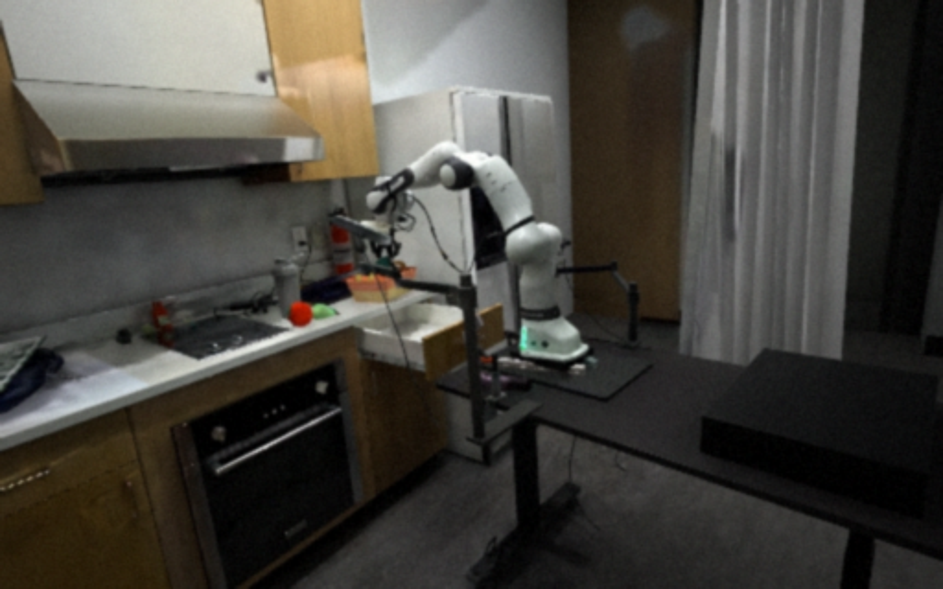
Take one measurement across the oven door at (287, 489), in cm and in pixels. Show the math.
True span ≈ 58.0 cm
Edges: (195, 532), (356, 458)
Span in pixels = √((356 − 195)² + (532 − 458)²) = 177 px
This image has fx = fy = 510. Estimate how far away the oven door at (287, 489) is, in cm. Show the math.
Distance = focal length × true span ÷ span in pixels = 510 × 58.0 ÷ 177 = 167.1 cm
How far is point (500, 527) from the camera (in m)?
2.001
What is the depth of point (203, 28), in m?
1.629
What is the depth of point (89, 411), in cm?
124.2
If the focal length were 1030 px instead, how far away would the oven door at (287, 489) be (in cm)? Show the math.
Distance = focal length × true span ÷ span in pixels = 1030 × 58.0 ÷ 177 = 337.5 cm
